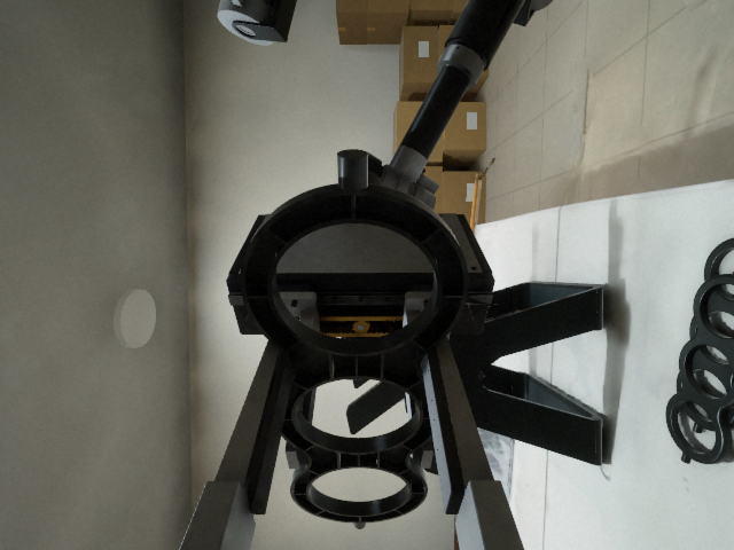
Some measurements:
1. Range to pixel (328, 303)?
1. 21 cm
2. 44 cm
1
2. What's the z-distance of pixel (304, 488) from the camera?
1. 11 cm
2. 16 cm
2
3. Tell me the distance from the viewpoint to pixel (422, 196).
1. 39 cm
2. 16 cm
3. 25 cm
1
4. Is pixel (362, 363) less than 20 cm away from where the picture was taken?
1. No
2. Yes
2
